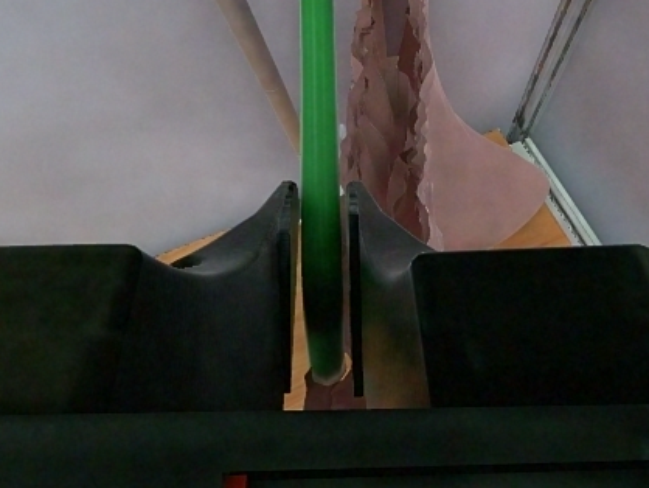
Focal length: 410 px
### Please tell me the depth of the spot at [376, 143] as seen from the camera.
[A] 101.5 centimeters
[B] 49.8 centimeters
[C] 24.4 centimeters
[C]

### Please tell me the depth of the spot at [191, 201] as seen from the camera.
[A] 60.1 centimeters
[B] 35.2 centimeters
[A]

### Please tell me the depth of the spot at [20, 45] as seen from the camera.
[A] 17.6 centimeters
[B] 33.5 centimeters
[B]

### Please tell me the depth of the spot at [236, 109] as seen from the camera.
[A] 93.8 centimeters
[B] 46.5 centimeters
[B]

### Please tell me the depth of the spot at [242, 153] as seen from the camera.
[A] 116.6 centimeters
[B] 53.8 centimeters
[B]

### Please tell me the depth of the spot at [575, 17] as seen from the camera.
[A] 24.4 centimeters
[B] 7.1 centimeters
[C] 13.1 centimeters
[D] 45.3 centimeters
[D]

